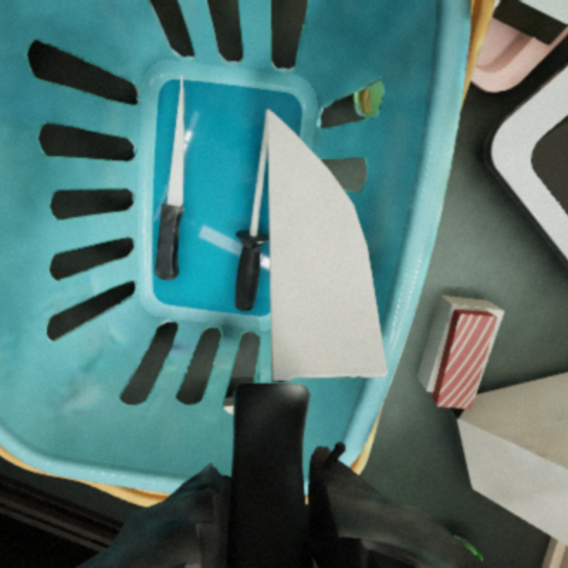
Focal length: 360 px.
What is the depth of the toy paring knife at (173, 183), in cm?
23.5
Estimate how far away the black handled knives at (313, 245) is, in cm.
8.9
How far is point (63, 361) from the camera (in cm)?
20.3
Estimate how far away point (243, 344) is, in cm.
28.6
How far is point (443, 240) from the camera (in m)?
0.253
